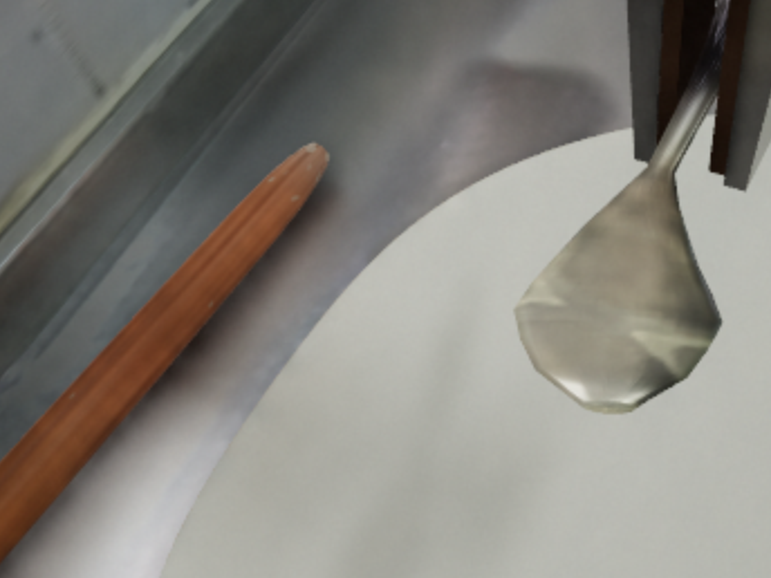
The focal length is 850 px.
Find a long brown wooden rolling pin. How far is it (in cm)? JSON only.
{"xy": [108, 390], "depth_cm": 32.0}
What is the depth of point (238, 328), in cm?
35.4
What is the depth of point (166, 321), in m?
0.335
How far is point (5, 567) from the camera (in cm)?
30.7
